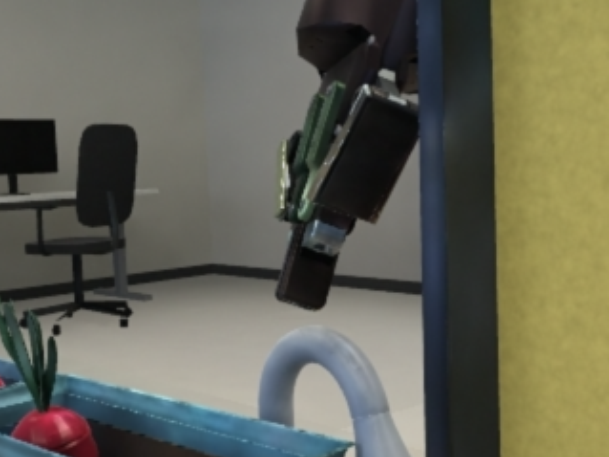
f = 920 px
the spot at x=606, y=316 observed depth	0.326 meters.
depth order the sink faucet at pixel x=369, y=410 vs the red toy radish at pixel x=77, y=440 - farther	The red toy radish.
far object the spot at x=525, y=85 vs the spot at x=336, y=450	The spot at x=336, y=450.
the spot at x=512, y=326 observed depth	0.354 meters.
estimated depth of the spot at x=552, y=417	0.344 meters.
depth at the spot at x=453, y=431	0.340 meters.
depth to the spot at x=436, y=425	0.342 meters.
